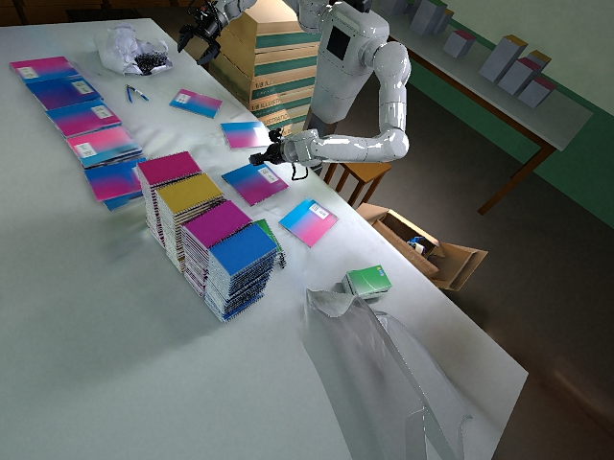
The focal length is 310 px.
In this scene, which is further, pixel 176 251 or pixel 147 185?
pixel 176 251

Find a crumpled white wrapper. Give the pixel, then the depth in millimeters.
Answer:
(120,48), 1335 millimeters

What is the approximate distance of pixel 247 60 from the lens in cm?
154.9

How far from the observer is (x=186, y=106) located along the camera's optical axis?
4.510ft

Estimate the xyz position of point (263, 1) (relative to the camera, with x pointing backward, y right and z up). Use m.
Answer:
(-1.545, -0.216, 1.134)

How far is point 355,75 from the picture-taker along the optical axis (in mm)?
1175

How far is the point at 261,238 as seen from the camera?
28.13 inches

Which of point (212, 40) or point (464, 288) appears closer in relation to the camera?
point (212, 40)

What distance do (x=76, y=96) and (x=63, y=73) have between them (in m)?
0.190

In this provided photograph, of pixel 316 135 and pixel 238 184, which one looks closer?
pixel 316 135

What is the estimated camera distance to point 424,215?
8.595ft

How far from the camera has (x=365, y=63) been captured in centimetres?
115.3

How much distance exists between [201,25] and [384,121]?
72.3 cm

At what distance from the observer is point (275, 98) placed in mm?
1805

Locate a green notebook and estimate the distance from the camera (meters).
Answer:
(362, 284), 0.986 meters

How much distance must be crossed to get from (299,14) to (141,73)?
0.752 m

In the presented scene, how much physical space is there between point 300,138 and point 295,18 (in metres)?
0.971

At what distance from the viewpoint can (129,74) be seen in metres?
1.408

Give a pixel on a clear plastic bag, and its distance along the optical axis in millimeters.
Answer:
(389,407), 705 millimeters

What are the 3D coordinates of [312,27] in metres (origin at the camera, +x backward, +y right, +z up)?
(-1.223, 0.021, 0.796)
